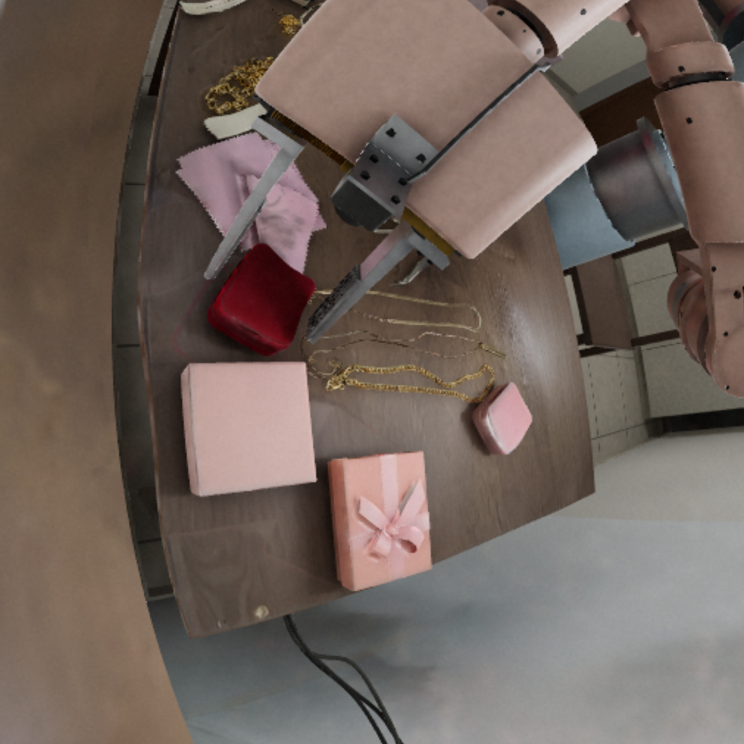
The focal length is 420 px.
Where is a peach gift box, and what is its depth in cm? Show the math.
Position in the image: (381, 510)
Edges: (376, 454), (387, 582)
Span in the image = √((387 - 376)² + (582 - 454)²) = 128 px
Physical span ≈ 9.1 cm
Depth = focal length · physical span / span in the image = 420 · 9.1 / 128 = 29.9 cm
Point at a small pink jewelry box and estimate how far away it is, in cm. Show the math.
Position in the image: (497, 416)
Edges: (488, 394), (517, 446)
Span in the image = √((517 - 488)² + (446 - 394)²) = 60 px
Physical span ≈ 5.6 cm
Depth = focal length · physical span / span in the image = 420 · 5.6 / 60 = 39.2 cm
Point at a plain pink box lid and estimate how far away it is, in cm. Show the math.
Position in the image: (227, 440)
Edges: (241, 363), (253, 489)
Span in the image = √((253 - 241)² + (489 - 363)²) = 127 px
Physical span ≈ 7.2 cm
Depth = focal length · physical span / span in the image = 420 · 7.2 / 127 = 23.8 cm
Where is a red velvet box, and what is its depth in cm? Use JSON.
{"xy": [277, 309], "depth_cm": 24.8}
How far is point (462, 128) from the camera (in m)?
0.156
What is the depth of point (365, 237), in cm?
33.2
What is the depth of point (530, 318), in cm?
45.6
